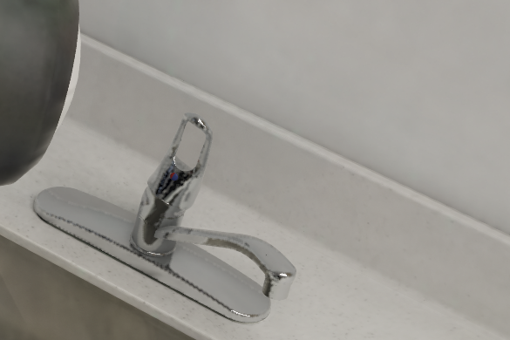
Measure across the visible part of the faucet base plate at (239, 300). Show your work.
Actual size ~ 25.6 cm
Edge pixels: (40, 191), (269, 312)
Size in the image = sqrt((269 - 40)**2 + (312 - 191)**2) = 259 px
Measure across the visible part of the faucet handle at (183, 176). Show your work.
Actual size ~ 4.3 cm
Edge pixels: (159, 163), (201, 185)
Size in the image = sqrt((201 - 159)**2 + (185 - 163)**2) = 47 px
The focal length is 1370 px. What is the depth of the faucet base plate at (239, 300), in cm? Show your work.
Distance = focal length * actual size / size in the image = 1370 * 25.6 / 259 = 135.4 cm
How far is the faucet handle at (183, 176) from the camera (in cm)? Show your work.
Distance = focal length * actual size / size in the image = 1370 * 4.3 / 47 = 125.3 cm
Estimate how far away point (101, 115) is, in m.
1.44
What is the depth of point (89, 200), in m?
1.34
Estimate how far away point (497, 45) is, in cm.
121.5
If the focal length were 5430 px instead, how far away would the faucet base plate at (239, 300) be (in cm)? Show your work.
Distance = focal length * actual size / size in the image = 5430 * 25.6 / 259 = 536.7 cm
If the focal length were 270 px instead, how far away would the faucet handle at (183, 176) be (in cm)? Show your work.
Distance = focal length * actual size / size in the image = 270 * 4.3 / 47 = 24.7 cm
